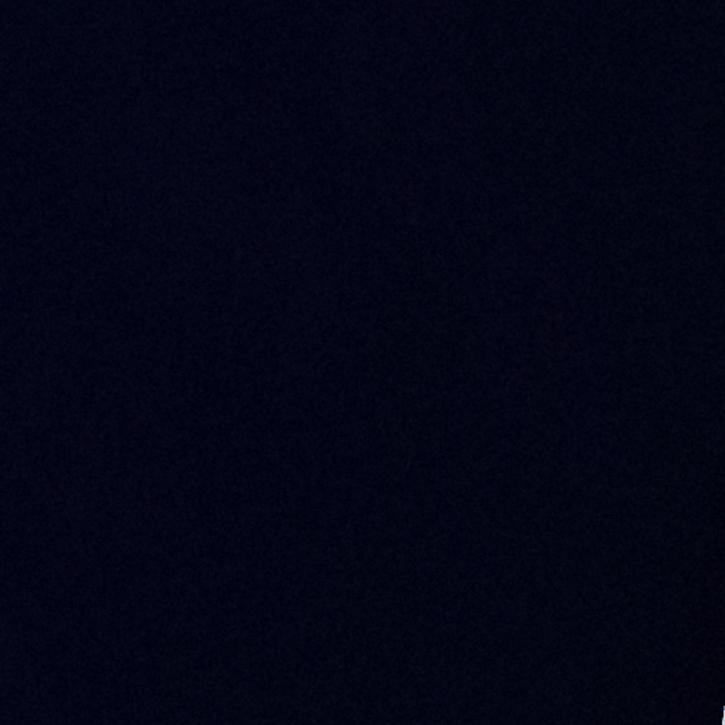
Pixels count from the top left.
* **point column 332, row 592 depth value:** 7cm.
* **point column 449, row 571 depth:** 7cm.
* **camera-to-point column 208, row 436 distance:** 7cm.
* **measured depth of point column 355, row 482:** 7cm.
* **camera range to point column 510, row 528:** 7cm.
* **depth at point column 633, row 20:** 7cm.
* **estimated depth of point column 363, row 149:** 7cm.
